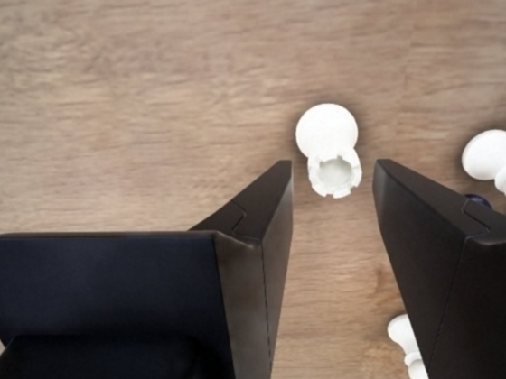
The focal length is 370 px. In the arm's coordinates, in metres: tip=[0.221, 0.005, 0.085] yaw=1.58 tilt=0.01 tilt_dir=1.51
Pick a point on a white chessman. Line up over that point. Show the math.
White chessman: pixel (330, 138)
Going straight down, the gripper lands at: (331, 170)
Gap right in the image ≈ 0.000 m
Gap up in the image ≈ 0.007 m
Image right, in the arm's axes = (cos(yaw), sin(yaw)) = (cos(1.58), sin(1.58)) = (-0.009, 1.000)
Image up, in the arm's axes = (-sin(yaw), cos(yaw)) = (-1.000, -0.009)
Move = gap right * image right + gap up * image up = 0.000 * (-0.009, 1.000) + 0.007 * (-1.000, -0.009) = (-0.007, 0.000) m
Goal = tip + move = (0.221, 0.005) + (-0.007, 0.000) = (0.214, 0.005) m
Length of the move = sqrt((-0.007)^2 + 0.000^2) = 0.007 m
Lined up before moving (within 0.02 m)? 0.007 < 0.02, so yes
